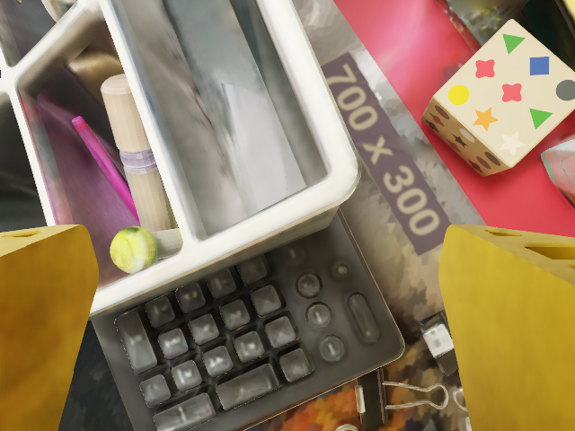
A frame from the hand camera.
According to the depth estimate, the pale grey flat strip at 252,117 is 25.3 cm from the camera.
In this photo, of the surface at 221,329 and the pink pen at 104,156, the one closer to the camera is the pink pen at 104,156.
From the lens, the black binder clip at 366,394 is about 25.4 cm away.
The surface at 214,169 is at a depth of 20.1 cm.
